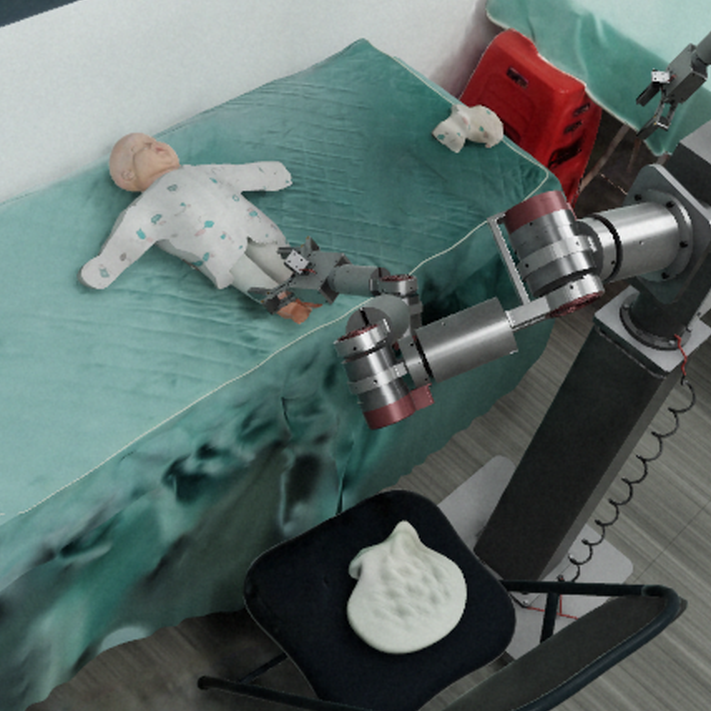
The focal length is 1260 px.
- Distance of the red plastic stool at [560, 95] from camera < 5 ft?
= nope
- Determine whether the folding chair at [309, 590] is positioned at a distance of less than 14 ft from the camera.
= yep
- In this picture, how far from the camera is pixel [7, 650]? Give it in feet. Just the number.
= 6.8
